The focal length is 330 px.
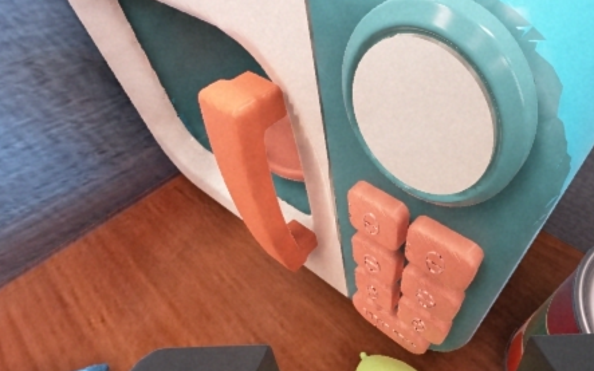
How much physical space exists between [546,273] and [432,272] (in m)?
0.13

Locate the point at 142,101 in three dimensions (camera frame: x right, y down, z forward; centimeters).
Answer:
(-7.8, -4.3, 22.2)

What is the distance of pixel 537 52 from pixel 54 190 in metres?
0.26

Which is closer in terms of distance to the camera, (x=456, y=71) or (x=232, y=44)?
(x=456, y=71)

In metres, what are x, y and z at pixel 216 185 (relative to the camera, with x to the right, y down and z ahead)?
(-0.042, 0.002, 0.218)

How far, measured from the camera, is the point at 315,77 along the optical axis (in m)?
0.09

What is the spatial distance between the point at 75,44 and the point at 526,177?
230 millimetres

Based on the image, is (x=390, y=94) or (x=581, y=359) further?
(x=390, y=94)

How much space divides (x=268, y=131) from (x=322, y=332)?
121 millimetres

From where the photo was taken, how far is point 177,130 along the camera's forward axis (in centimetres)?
23.3

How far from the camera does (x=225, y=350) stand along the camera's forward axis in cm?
5.2

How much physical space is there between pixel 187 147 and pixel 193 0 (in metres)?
0.13

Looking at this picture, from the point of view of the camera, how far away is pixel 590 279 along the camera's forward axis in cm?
8.4

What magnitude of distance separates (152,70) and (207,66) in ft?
0.11

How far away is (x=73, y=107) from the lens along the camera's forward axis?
0.750 ft

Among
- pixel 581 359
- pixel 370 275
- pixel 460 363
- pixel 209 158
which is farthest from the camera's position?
pixel 209 158

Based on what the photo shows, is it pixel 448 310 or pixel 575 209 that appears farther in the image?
pixel 575 209

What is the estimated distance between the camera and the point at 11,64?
207 millimetres

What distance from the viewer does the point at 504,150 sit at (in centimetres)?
4.9

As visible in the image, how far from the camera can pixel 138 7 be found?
7.88 inches

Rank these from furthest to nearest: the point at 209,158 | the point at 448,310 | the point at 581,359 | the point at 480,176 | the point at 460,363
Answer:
the point at 209,158, the point at 460,363, the point at 448,310, the point at 480,176, the point at 581,359

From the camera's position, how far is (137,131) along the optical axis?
0.25 m

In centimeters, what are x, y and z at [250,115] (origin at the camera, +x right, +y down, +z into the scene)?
(-1.0, -1.8, 10.0)
